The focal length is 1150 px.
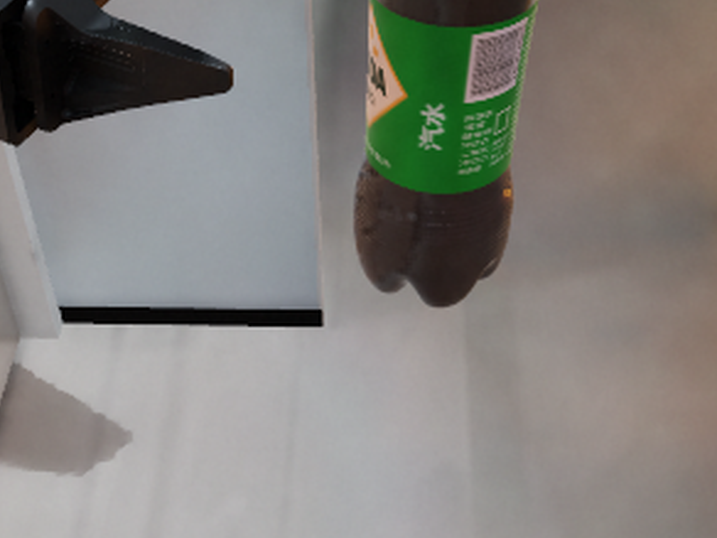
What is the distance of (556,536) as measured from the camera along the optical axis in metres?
1.419

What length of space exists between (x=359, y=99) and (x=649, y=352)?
740mm

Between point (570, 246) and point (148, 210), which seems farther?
point (570, 246)

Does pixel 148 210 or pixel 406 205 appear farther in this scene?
pixel 148 210

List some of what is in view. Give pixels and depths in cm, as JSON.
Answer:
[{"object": "cola bottle", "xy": [426, 131], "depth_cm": 43.4}]

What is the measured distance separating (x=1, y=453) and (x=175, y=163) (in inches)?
18.13

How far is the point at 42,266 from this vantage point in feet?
5.212

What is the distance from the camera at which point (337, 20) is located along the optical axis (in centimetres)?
228.8

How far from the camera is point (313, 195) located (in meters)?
1.507

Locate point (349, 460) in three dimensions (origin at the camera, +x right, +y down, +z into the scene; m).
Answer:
(-0.011, 0.252, 1.504)

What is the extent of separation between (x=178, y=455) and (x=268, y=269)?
0.289 meters

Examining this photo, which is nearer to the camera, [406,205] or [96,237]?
[406,205]

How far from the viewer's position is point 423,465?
149.8cm

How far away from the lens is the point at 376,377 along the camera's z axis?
1.610m

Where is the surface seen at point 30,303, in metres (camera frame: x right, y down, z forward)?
(-0.471, 0.049, 1.618)

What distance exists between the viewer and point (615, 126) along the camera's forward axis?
202.3 centimetres

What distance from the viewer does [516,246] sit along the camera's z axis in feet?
5.918

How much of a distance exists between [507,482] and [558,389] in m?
0.178
